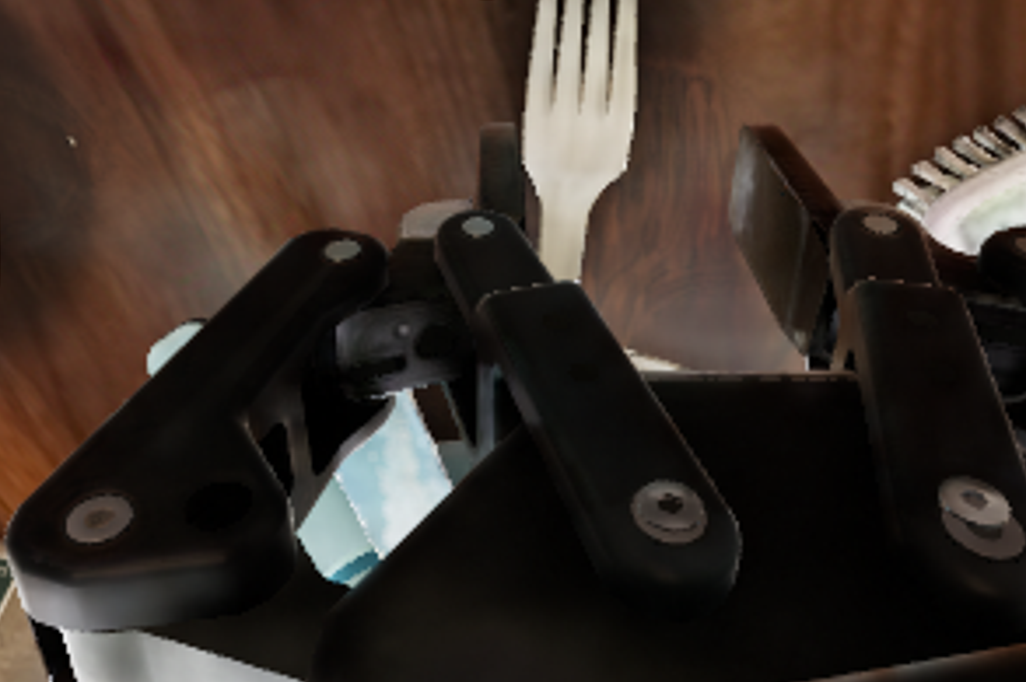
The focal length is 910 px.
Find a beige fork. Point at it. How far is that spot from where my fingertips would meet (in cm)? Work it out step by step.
Where the fingertips would meet: pixel (626, 165), depth ≈ 17.2 cm
Beige fork: pixel (562, 166), depth ≈ 21.9 cm
Forward = object depth − fingertip depth = 21.9 − 17.2 = 4.7 cm
Right of the fingertips ≈ -0.9 cm
Down from the fingertips ≈ -0.3 cm
Distance = √(forward² + right² + down²) = √(4.7² + (-0.9)² + (-0.3)²) = 4.8 cm
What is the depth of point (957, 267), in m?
0.126
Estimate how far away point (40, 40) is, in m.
0.214
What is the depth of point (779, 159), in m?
0.150
